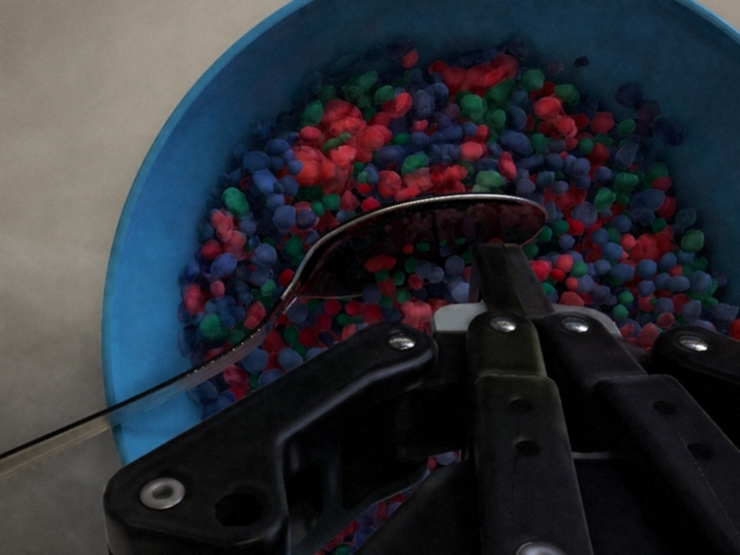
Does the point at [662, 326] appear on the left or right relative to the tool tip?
Right.
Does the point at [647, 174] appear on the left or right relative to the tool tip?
Right.
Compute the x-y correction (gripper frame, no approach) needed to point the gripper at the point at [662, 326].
Right 1.9 inches, down 0.7 inches.
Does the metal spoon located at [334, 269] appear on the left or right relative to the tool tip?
Left.
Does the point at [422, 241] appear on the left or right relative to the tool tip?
Left.
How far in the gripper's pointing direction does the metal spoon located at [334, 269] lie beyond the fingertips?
~0.5 inches.
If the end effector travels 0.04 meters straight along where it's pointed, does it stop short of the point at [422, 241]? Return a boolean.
False
